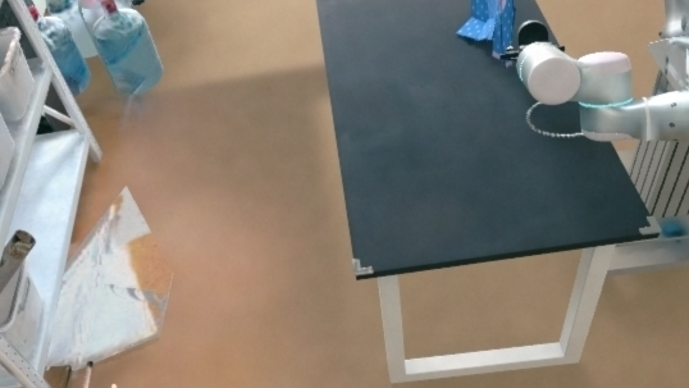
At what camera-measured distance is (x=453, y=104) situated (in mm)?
1972

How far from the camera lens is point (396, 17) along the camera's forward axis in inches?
88.45

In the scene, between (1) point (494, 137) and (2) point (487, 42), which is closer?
(1) point (494, 137)

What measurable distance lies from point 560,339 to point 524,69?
3.599 feet

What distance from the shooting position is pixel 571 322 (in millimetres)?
2095

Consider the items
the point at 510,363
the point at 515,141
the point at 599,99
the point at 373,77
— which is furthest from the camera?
the point at 510,363

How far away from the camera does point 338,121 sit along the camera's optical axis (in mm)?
1976

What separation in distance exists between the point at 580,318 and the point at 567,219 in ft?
1.570

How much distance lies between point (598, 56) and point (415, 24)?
2.805ft

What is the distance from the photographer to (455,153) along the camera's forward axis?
1859 millimetres

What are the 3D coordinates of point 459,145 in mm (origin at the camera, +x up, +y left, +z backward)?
(131, -303, -1875)

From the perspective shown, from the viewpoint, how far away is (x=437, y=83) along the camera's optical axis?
2031 millimetres

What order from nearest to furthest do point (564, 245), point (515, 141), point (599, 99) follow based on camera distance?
point (599, 99), point (564, 245), point (515, 141)

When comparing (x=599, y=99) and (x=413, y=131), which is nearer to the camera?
(x=599, y=99)

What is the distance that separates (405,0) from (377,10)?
10.3 centimetres

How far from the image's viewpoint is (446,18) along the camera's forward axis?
221.5 cm

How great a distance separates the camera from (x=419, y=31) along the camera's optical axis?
2.189 m

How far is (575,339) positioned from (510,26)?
0.945 meters

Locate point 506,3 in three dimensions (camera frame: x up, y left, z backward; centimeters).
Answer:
(50.0, -42.3, -182.8)

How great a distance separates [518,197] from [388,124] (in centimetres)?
40.8

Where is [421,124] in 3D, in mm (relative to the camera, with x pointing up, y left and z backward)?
(193, -213, -1934)

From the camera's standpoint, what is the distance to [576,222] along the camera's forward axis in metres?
1.692

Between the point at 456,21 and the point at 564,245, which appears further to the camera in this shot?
the point at 456,21
